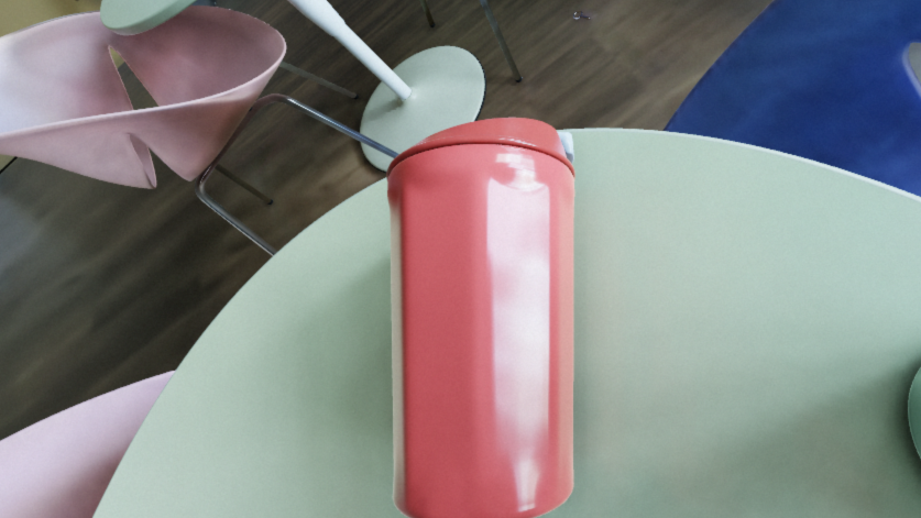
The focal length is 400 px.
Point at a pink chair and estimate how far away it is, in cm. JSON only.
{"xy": [211, 98], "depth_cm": 74.5}
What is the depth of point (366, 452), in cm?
21.0
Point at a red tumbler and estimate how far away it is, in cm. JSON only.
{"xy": [450, 383], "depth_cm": 13.1}
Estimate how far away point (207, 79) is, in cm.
108.7
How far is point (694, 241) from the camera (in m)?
0.185
